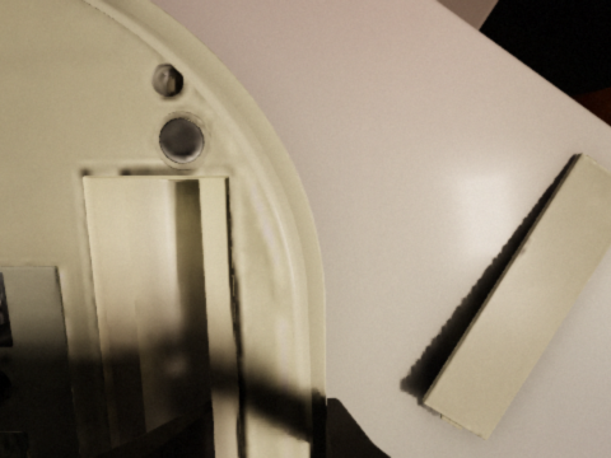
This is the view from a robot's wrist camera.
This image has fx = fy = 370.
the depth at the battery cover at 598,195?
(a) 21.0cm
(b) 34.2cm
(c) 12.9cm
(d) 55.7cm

(c)

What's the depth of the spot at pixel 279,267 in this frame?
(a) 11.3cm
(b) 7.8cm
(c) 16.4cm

(b)

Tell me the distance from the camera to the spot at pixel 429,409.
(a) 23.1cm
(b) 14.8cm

(b)

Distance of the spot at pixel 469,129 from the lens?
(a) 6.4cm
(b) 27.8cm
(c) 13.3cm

(c)

